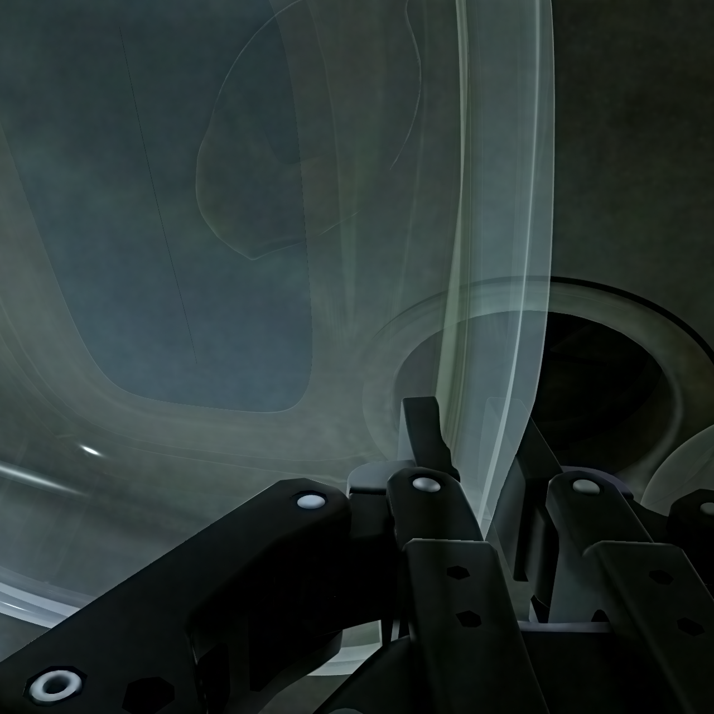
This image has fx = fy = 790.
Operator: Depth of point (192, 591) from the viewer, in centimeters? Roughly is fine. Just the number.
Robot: 10
